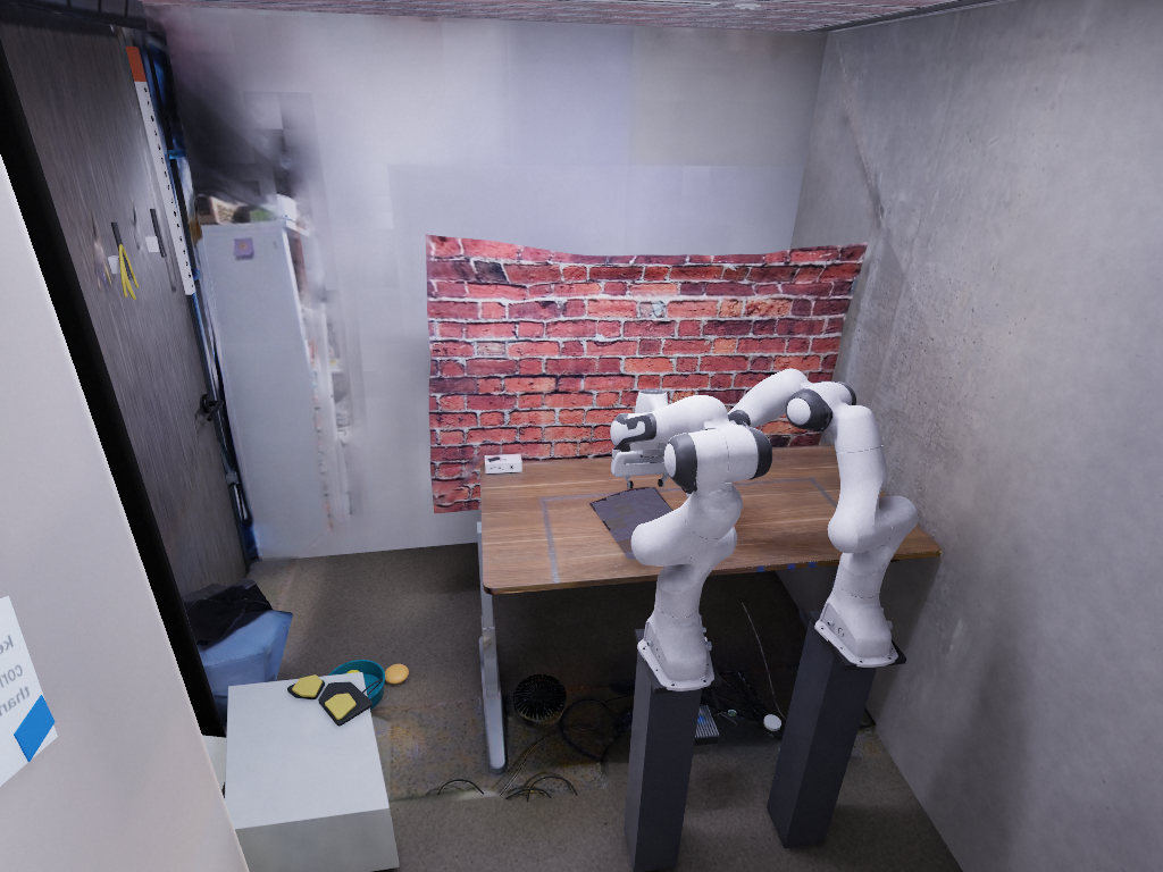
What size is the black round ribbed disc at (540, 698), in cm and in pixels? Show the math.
Physical span ≈ 21.3 cm
Edges: (540, 674), (540, 728)
Apparent span = 728 - 674 = 54 px
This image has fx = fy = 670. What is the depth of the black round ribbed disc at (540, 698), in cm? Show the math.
Depth = focal length × physical span / apparent span = 670 × 21.3 / 54 = 264.3 cm
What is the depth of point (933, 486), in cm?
221.2
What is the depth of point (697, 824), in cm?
222.3
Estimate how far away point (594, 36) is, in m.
2.696
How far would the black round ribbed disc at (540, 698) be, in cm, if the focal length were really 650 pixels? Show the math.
Depth = focal length × physical span / apparent span = 650 × 21.3 / 54 = 256.4 cm
